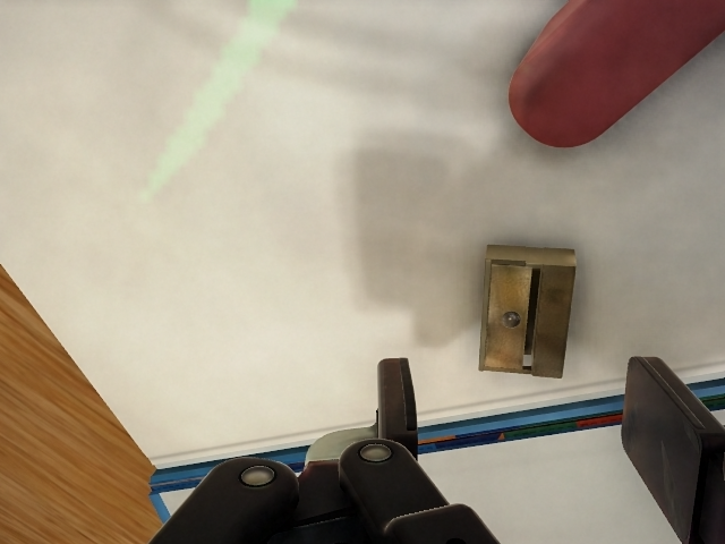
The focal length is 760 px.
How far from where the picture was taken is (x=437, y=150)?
16.3 cm

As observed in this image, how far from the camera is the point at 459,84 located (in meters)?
0.154

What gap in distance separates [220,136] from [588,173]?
81 mm

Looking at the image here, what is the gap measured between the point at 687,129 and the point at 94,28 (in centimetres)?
12.4

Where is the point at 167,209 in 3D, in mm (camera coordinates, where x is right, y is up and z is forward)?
(-47, 15, 184)

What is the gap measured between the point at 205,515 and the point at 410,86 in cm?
9.4

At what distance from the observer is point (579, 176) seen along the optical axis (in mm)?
161

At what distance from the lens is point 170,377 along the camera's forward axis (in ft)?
0.715

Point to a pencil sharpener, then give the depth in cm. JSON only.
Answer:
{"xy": [508, 328], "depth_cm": 17.6}

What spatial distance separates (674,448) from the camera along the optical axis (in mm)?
138

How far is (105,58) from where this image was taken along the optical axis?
0.539ft

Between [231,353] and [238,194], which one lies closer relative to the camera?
[238,194]

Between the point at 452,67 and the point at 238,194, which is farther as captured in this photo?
the point at 238,194

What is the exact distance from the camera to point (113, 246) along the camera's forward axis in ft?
0.636

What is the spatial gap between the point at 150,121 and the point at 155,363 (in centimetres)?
7.5

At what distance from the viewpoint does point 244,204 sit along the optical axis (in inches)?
7.07

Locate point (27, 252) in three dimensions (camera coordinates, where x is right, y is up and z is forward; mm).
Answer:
(-88, 5, 200)

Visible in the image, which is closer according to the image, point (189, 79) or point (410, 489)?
point (410, 489)
